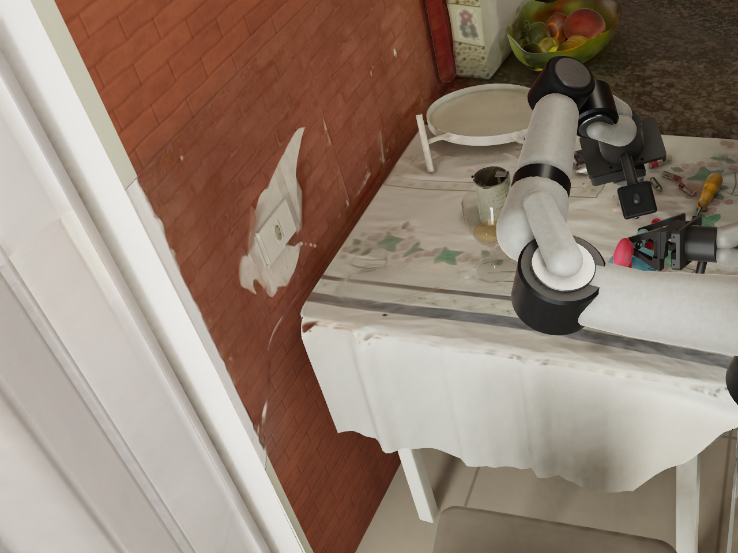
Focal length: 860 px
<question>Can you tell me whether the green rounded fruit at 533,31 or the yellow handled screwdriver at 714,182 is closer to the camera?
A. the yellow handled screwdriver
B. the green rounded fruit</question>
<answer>A. the yellow handled screwdriver</answer>
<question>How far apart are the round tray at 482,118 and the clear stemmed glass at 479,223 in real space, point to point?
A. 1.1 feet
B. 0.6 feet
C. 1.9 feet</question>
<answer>C. 1.9 feet</answer>
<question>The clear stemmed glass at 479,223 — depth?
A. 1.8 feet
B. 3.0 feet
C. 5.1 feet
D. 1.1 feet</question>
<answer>C. 5.1 feet</answer>
